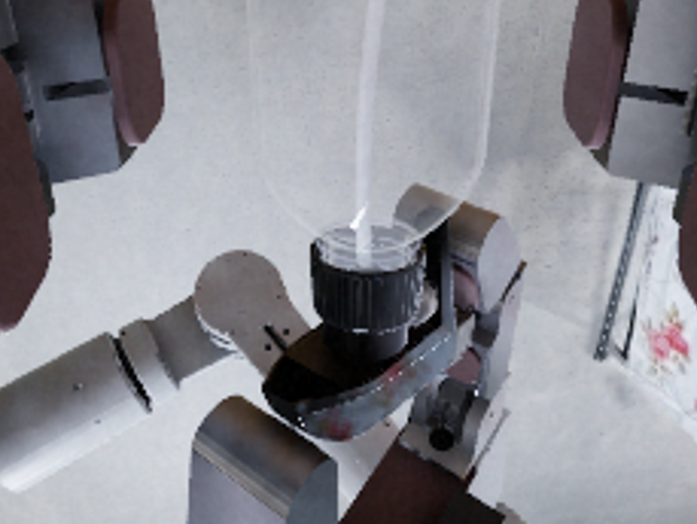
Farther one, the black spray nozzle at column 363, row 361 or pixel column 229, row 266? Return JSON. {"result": "pixel column 229, row 266"}
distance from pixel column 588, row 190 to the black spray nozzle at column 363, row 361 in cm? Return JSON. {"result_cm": 101}
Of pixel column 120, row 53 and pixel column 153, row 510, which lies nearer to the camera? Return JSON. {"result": "pixel column 120, row 53"}
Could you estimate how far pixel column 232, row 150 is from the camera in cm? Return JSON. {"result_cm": 93}
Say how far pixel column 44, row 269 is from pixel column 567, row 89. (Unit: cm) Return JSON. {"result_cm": 11}
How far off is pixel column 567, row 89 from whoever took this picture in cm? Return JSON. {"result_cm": 14}
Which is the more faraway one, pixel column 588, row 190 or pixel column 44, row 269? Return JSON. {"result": "pixel column 588, row 190"}
